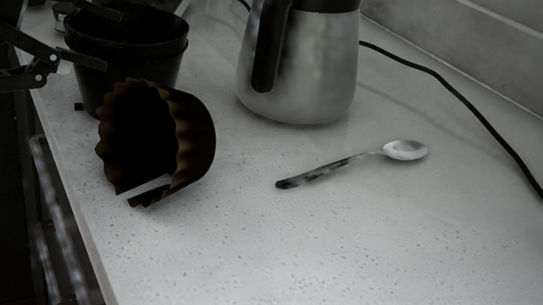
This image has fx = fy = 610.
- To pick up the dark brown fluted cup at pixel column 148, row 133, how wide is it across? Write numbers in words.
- Twelve centimetres.
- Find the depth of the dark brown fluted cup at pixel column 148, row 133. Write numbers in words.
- Sixty-two centimetres.
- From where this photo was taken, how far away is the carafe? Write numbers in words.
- Seventy-one centimetres.
